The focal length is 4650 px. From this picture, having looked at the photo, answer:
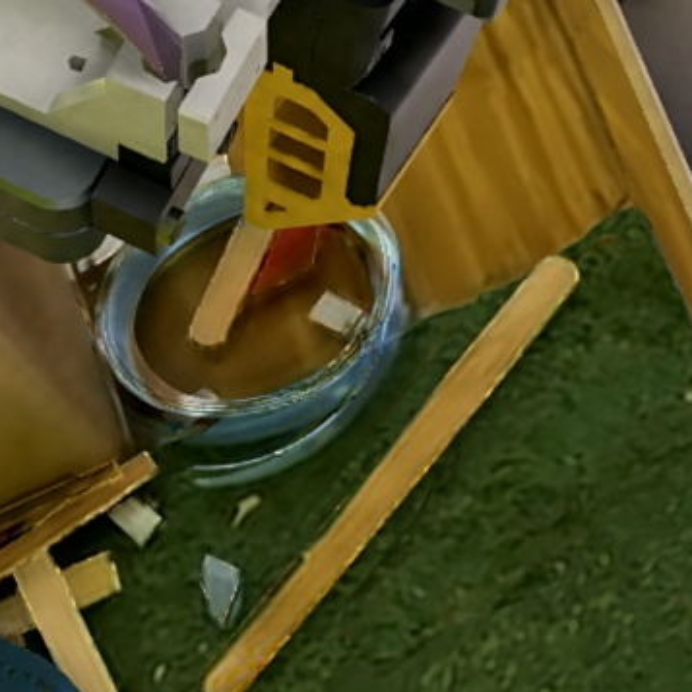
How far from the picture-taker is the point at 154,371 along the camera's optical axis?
3.170 feet

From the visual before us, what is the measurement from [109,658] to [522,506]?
0.089 m

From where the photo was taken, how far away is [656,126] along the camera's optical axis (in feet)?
3.121

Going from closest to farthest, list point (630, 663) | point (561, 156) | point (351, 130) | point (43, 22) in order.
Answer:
point (43, 22) < point (351, 130) < point (630, 663) < point (561, 156)

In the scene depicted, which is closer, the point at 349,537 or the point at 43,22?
the point at 43,22

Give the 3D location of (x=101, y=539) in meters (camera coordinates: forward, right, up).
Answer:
(0.946, -0.050, -0.039)

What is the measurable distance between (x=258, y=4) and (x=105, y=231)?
0.141ft

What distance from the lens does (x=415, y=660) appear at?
91.1 cm

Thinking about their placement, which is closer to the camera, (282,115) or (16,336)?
(282,115)

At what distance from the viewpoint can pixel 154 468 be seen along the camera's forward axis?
37.14 inches

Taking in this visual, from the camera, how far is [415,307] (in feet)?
3.124

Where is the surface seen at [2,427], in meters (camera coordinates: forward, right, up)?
(0.924, -0.068, -0.016)

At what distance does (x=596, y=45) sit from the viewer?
3.162 feet

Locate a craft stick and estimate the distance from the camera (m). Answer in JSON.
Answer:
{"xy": [295, 594], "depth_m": 0.923}

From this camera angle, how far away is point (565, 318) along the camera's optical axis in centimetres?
93.1

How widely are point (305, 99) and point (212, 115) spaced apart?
0.092 meters

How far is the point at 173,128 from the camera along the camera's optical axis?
2.321 feet

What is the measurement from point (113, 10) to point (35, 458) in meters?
0.269
